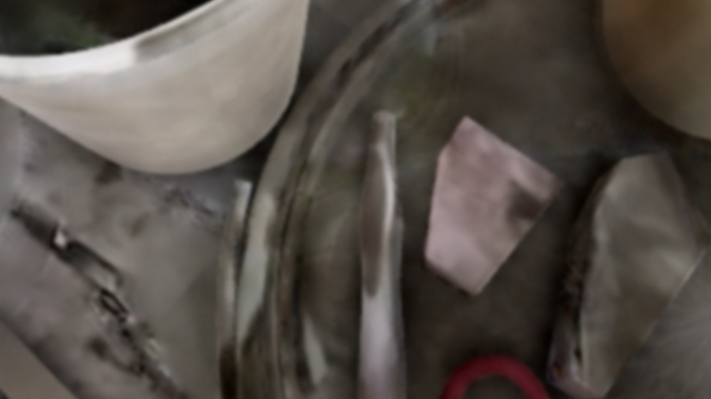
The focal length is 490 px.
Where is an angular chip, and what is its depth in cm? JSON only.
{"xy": [633, 207], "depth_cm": 13.4}
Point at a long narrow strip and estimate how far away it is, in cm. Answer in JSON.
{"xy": [380, 211], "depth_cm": 13.8}
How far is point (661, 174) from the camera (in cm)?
13.7
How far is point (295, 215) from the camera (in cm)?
13.8
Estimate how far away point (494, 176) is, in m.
0.146
